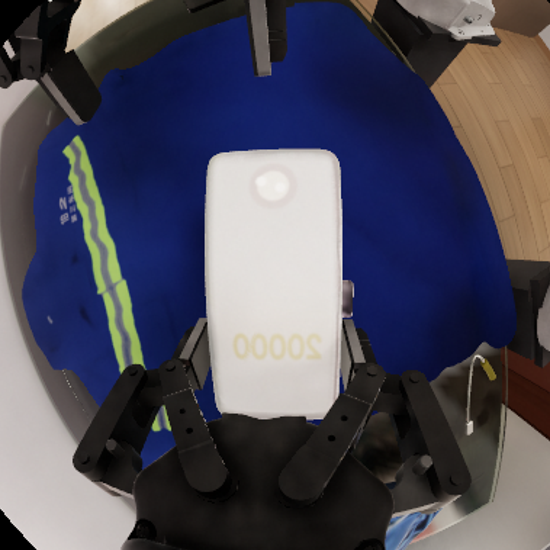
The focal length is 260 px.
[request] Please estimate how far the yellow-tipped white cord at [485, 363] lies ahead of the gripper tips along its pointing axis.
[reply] 95 mm
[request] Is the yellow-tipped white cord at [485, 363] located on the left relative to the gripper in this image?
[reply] nope
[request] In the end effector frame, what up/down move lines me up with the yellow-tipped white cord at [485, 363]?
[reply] down by 155 mm
